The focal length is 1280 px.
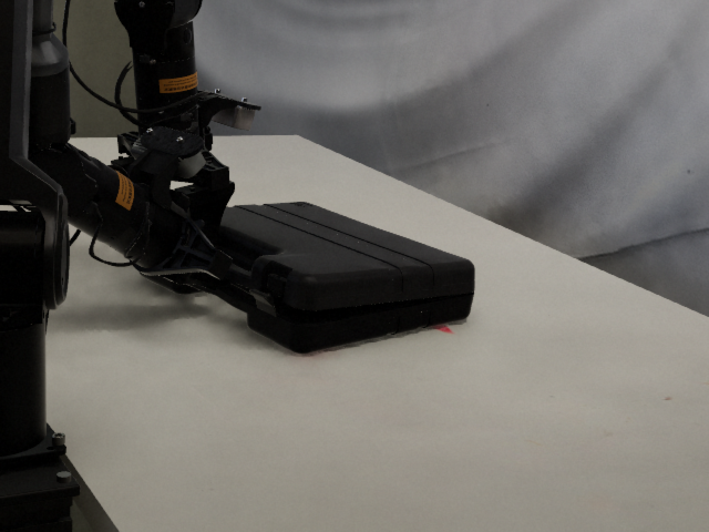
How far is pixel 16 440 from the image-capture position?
80.4cm

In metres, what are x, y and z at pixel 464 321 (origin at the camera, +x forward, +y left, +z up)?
(1.212, -0.104, -0.053)

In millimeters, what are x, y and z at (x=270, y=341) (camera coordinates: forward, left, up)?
(1117, 73, -66)

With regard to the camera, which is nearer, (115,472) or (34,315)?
(34,315)

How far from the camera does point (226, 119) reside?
1231mm

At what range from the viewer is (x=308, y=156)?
193.4cm

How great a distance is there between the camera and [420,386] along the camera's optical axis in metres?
1.04

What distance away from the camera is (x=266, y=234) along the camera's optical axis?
1.21 metres

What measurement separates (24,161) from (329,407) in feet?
1.04

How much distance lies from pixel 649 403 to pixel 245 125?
46.4 centimetres

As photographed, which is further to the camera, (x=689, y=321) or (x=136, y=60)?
(x=689, y=321)

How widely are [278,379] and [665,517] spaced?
1.094ft

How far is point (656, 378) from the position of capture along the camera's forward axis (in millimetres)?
1100

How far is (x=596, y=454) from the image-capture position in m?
0.93

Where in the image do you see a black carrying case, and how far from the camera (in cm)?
[316, 252], 115.8 cm

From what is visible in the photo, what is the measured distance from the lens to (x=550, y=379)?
1.08 metres

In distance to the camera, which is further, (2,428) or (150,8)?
(150,8)

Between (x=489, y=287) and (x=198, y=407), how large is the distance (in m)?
0.46
